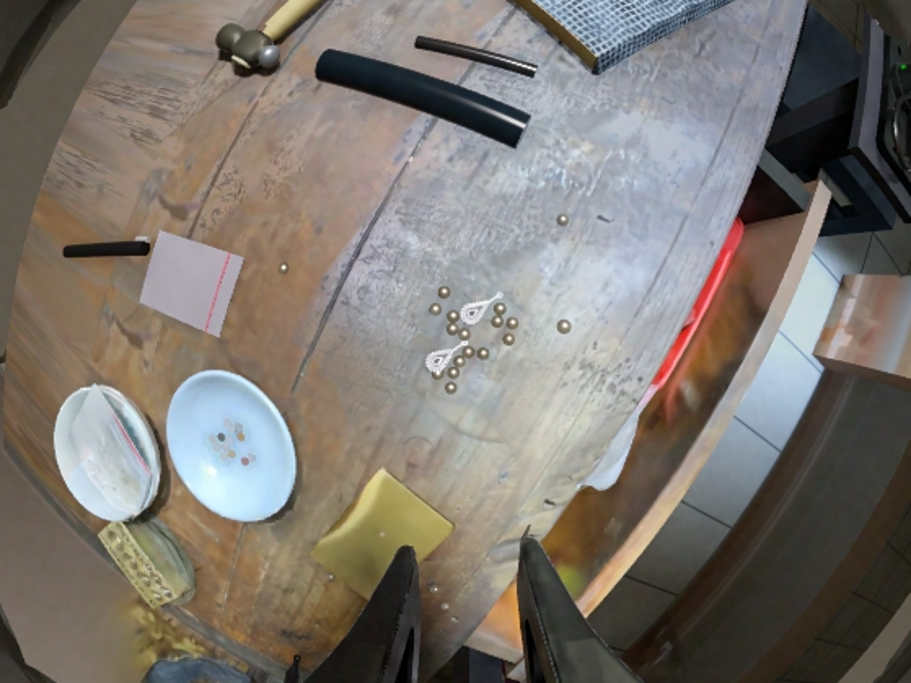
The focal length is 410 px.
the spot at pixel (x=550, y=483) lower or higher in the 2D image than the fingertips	higher
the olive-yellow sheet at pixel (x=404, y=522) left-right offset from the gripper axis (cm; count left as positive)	+3.8
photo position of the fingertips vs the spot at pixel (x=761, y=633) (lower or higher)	higher
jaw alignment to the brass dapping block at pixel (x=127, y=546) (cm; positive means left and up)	[+26.7, -14.2]
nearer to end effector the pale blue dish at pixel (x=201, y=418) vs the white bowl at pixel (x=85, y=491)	pale blue dish
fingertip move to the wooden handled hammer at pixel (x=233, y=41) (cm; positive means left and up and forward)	[+14.4, +18.4, +18.4]
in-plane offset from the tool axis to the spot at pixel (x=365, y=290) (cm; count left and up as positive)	[+5.5, +2.2]
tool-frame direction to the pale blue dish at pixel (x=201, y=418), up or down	down
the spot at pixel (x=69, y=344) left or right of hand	left
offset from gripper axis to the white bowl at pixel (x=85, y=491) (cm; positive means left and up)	[+27.8, -8.4]
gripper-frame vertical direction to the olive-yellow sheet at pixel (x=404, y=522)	down
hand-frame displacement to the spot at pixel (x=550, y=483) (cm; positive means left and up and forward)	[-4.7, -8.1, +11.0]
